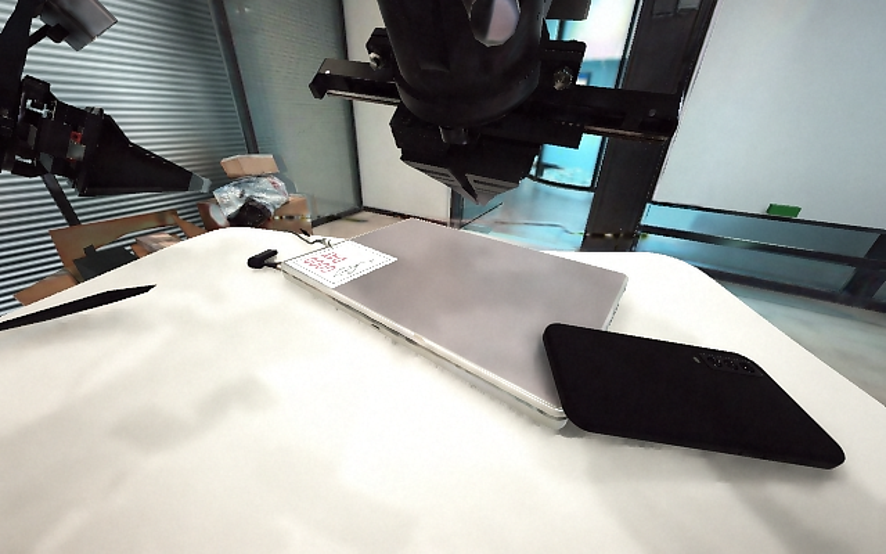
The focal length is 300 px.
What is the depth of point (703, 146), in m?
1.485
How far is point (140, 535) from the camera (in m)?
0.140
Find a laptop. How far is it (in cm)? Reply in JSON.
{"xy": [492, 328], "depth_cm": 24.7}
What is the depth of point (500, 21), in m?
0.070
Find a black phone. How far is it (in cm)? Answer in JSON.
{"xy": [602, 378], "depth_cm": 18.8}
